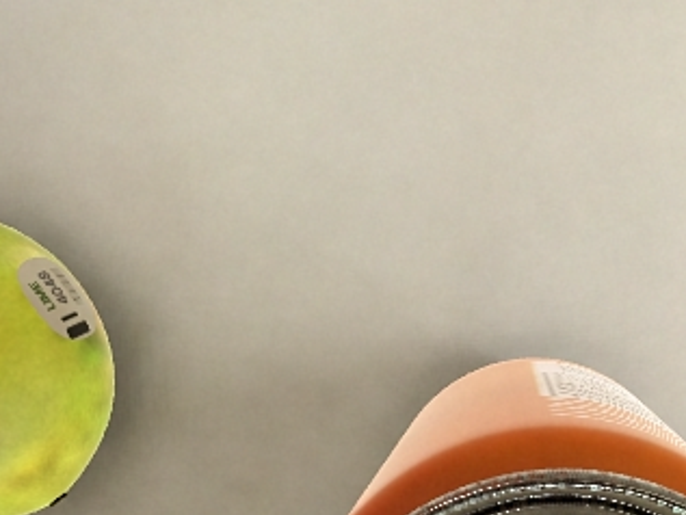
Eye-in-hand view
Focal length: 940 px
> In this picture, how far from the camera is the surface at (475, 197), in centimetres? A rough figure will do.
21 centimetres or so.
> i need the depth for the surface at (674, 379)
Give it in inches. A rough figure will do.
I'd estimate 8 inches.
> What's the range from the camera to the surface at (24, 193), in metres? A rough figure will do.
The depth is 0.22 metres.
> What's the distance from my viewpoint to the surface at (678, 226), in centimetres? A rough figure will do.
Around 20 centimetres.
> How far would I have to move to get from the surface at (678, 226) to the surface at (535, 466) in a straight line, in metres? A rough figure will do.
Straight line: 0.13 metres.
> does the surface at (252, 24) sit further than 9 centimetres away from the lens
yes
